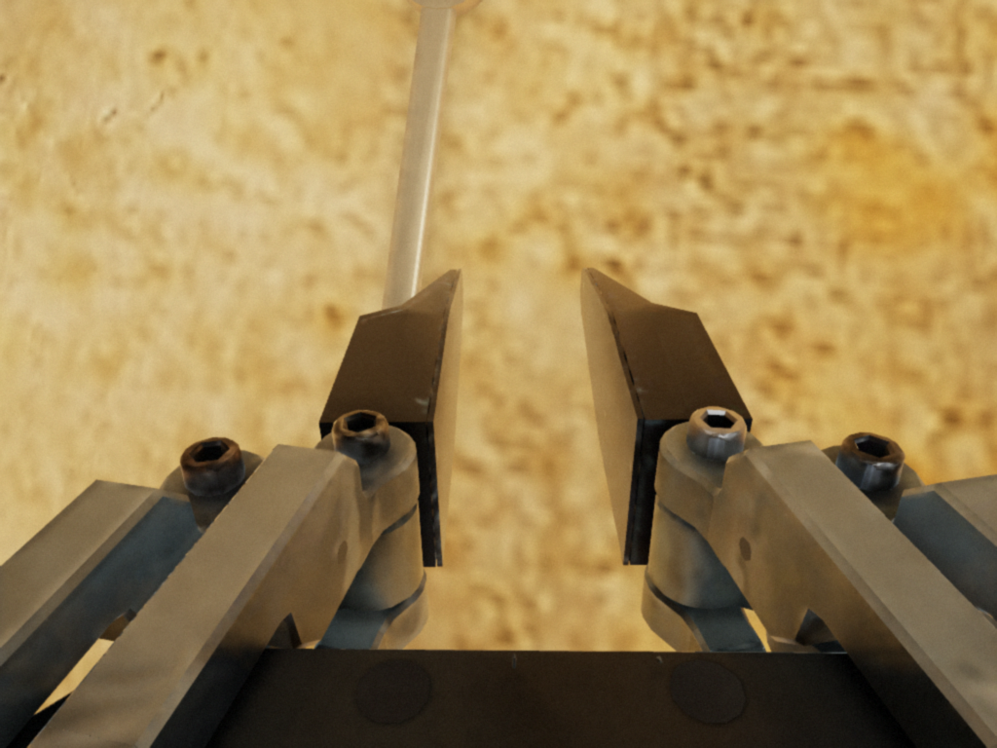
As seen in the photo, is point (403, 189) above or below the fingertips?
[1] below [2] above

[2]

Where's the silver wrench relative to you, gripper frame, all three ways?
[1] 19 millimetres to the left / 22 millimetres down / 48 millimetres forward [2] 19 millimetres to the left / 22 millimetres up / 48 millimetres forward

[2]

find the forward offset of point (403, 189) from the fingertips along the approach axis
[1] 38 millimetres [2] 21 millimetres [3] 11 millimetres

[1]

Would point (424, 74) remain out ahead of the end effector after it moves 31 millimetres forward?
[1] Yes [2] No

[1]

